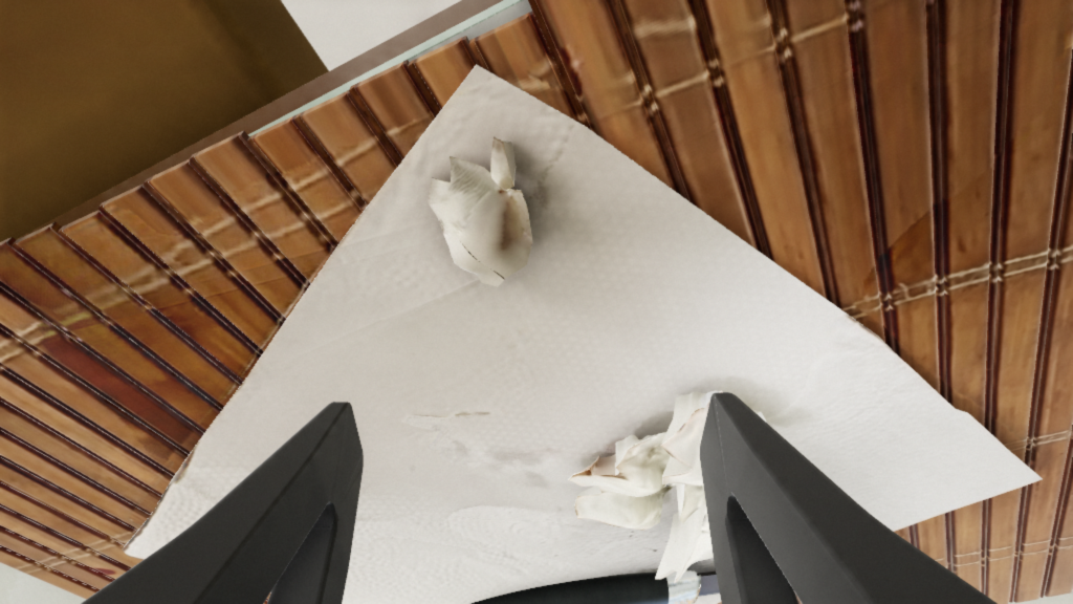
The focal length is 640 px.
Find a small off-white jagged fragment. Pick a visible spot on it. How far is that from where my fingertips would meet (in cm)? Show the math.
Where the fingertips would meet: pixel (529, 426), depth ≈ 10.2 cm
Small off-white jagged fragment: pixel (489, 225), depth ≈ 12.6 cm
Ahead = object depth - fingertip depth = 12.6 - 10.2 = 2.4 cm
Right of the fingertips ≈ -0.8 cm
Down from the fingertips ≈ -3.5 cm
Total distance = √(ahead² + right² + down²) = √(2.4² + (-0.8)² + (-3.5)²) = 4.3 cm
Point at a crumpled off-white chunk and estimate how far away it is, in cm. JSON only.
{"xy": [653, 459], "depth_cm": 18.0}
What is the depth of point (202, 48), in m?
0.41
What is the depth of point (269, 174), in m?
0.13
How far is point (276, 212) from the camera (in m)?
0.13
